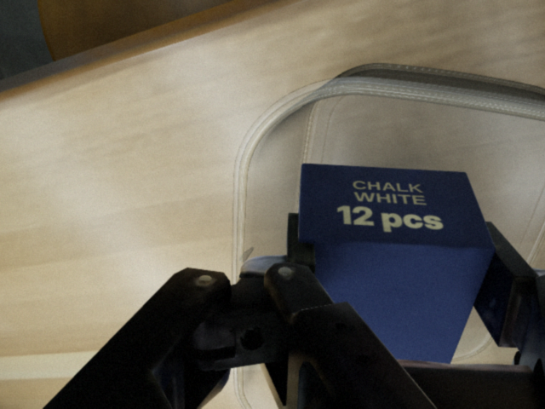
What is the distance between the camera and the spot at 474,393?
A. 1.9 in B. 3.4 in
B. 3.4 in
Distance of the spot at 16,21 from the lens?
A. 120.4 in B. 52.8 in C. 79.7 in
B. 52.8 in
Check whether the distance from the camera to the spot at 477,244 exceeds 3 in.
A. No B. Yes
B. Yes
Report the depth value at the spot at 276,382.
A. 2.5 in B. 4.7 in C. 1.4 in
B. 4.7 in
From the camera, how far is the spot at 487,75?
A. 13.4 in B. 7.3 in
B. 7.3 in
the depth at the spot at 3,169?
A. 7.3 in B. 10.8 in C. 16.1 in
B. 10.8 in
